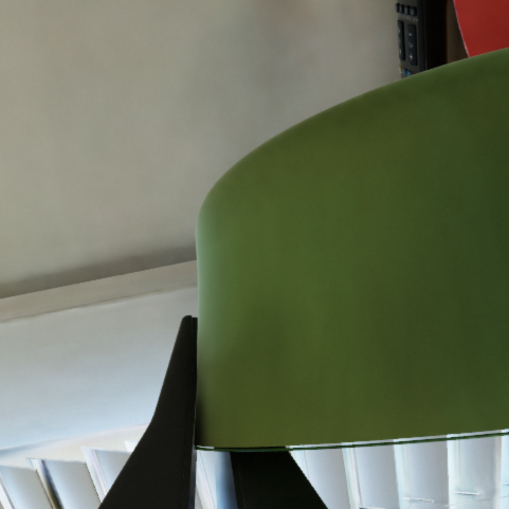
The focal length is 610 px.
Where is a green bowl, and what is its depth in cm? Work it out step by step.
Pixel: (324, 333)
Endpoints: (360, 94), (360, 447)
Size in pixels = 447 - 94 = 353 px
Actual size ~ 4.6 cm
Depth = focal length * actual size / size in pixels = 610 * 4.6 / 353 = 7.9 cm
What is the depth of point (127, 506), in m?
0.087
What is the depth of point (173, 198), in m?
0.516
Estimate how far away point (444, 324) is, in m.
0.069
